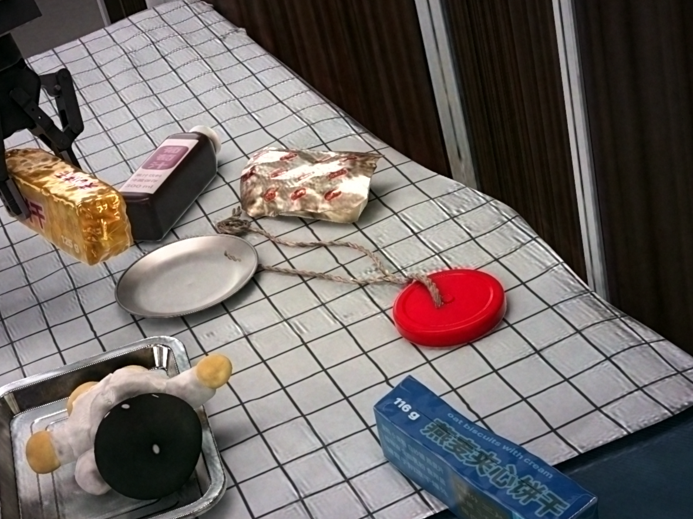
please estimate depth for the dark bottle at [162, 193]
(in meters)
1.46
Distance of the blue cookie box at [518, 510] from the lens (meters)?
0.96
Give the depth of the red disc at [456, 303] relative to the camera. (in meters)
1.24
